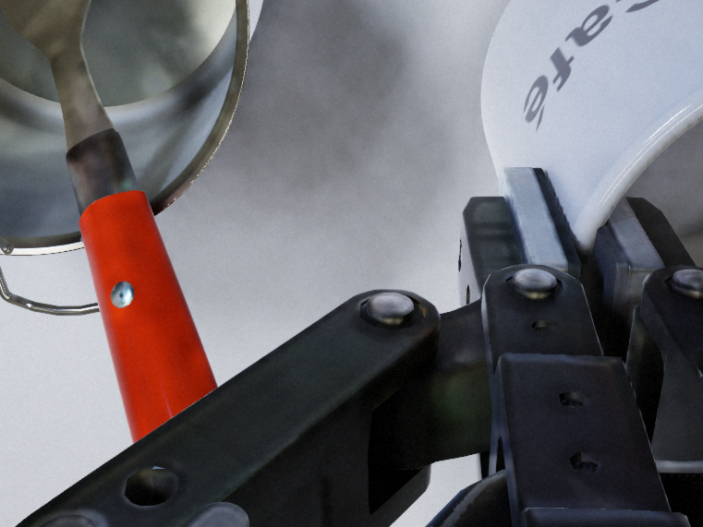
range the red-handled utensil seen at (137, 344) to the point at (38, 254):
38 millimetres.
the point at (147, 337) depth estimate:
173 millimetres.
deeper object, the red-handled utensil seen at (137, 344) vs the point at (36, 477):
The point at (36, 477).
the point at (314, 294) camera range:
279 millimetres.
distance from the point at (81, 152) to the point at (446, 480):
168 millimetres.
the point at (29, 131) distance from viewpoint:
247 millimetres.
